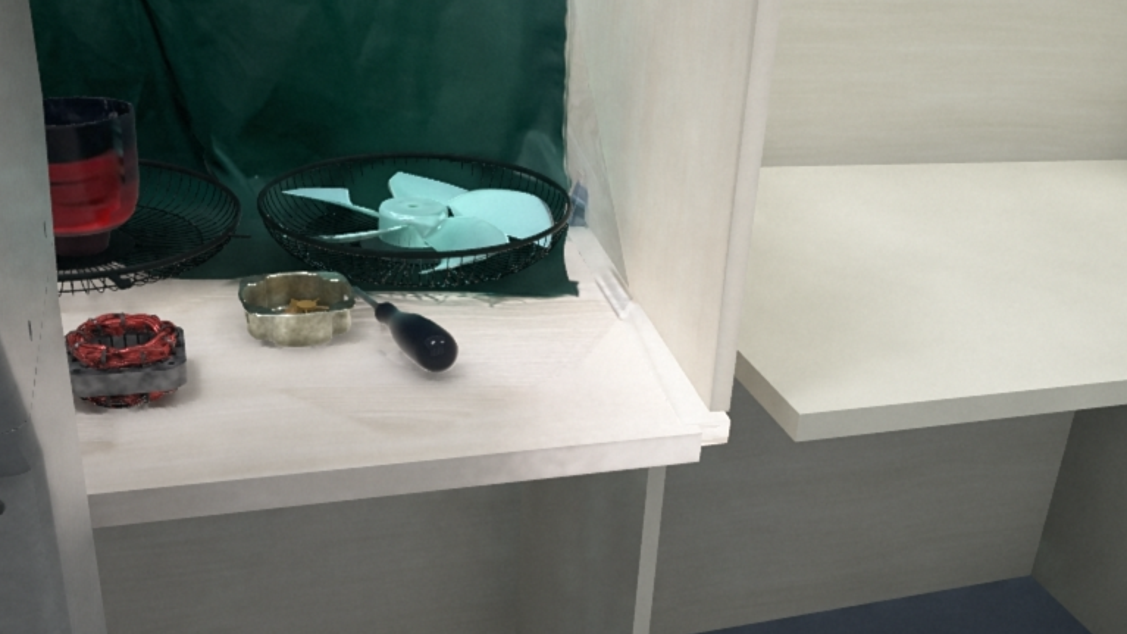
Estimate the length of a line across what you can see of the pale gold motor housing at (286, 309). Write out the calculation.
Physical size ≈ 8.0 cm
Opposite edges: (244, 309), (350, 309)
Apparent size = 350 − 244 = 106 px
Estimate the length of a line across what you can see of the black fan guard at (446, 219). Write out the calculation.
Physical size ≈ 29.2 cm
Opposite edges: (263, 219), (568, 219)
Apparent size = 568 − 263 = 305 px
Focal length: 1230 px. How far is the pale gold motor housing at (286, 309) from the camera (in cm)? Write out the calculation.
Distance from the camera = focal length × physical size ÷ apparent size = 1230 × 8.0 ÷ 106 = 92.8 cm
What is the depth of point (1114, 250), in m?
1.407
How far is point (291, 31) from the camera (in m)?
1.209
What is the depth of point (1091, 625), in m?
2.001
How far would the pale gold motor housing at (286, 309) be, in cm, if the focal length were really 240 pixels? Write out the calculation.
Distance from the camera = focal length × physical size ÷ apparent size = 240 × 8.0 ÷ 106 = 18.1 cm
